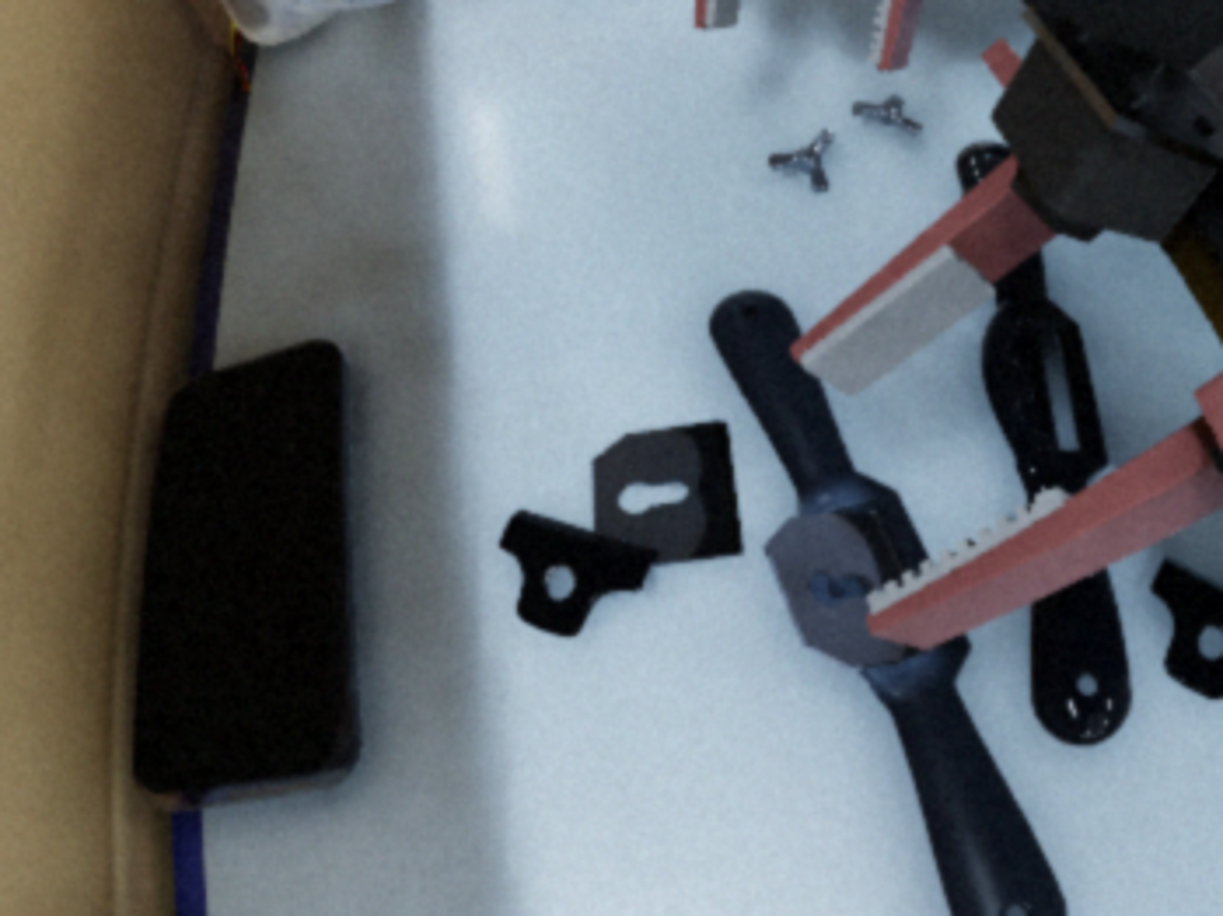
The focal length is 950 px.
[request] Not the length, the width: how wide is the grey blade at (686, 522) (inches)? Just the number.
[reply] 1.6
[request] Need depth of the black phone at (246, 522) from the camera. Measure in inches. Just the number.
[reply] 11.1
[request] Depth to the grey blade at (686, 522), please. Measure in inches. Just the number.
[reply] 10.4
